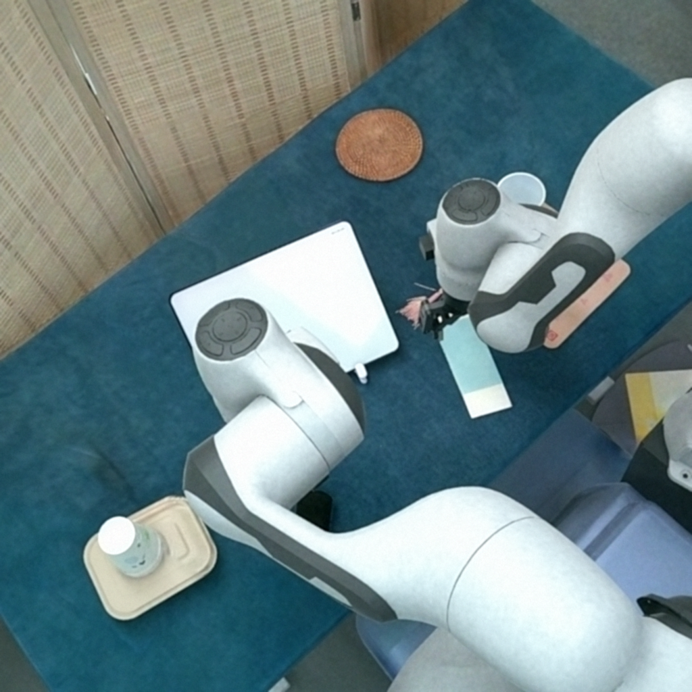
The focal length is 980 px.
> How do pixel (307,252) and the brown woven round coaster located at (390,143) compare, which is closer to the camera?
Pixel (307,252).
> Along the viewing direction, how far away is pixel (481,489) (m)?
Approximately 0.75 m.
> Can you tell how far pixel (232,30) is from the camera (m)?
Approximately 1.68 m.
> What's the distance from my viewpoint to pixel (132,424) (m)?
Depth: 1.56 m.
> Using depth, how far is the brown woven round coaster located at (390,143) from pixel (380,156) (m)?
I get 0.03 m.
> Estimate how far from the lens pixel (380,156) is. [m]
Around 1.72 m.
> Tell me the distance from the viewpoint to pixel (21,475). [m]
That's 1.54 m.
